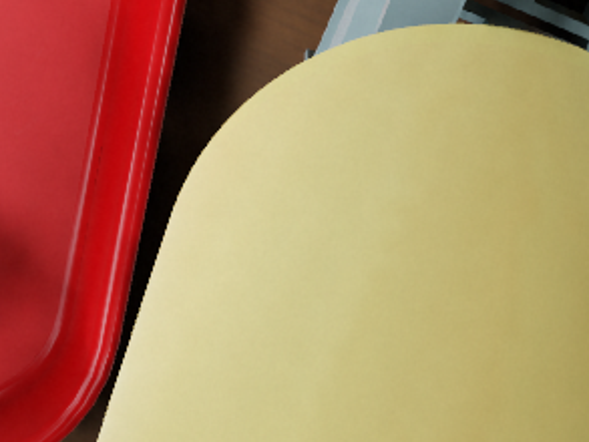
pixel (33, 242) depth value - 30.2 centimeters
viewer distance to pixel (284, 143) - 12.1 centimeters
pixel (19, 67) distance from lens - 28.8 centimeters
